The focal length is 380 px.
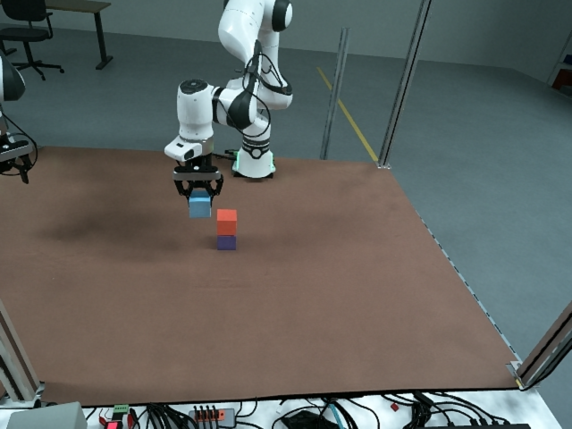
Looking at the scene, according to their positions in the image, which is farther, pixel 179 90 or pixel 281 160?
pixel 281 160

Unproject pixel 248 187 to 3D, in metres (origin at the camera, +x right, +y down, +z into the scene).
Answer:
(-0.155, -0.114, 1.591)

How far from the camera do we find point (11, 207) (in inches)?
51.68

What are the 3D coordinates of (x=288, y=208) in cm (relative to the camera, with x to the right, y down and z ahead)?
(0.9, -2.3, 149.0)

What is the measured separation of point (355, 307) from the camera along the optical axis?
1107mm

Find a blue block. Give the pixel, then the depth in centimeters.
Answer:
(195, 202), 109.6 centimeters

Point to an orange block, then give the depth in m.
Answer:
[225, 215], 1.202 m

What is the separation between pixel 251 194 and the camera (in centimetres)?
154.7

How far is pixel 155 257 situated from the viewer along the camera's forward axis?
3.892 ft

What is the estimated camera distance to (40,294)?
40.31 inches

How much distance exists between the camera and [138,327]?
0.971 metres

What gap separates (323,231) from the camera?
1.390 metres

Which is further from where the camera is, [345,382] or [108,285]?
[108,285]

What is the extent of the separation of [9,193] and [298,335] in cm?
117.2

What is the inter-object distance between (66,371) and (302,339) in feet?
1.823

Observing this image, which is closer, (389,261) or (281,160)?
(389,261)

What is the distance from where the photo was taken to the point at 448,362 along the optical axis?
984mm

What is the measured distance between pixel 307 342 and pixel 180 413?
1.154 ft

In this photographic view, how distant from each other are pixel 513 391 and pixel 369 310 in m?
0.394
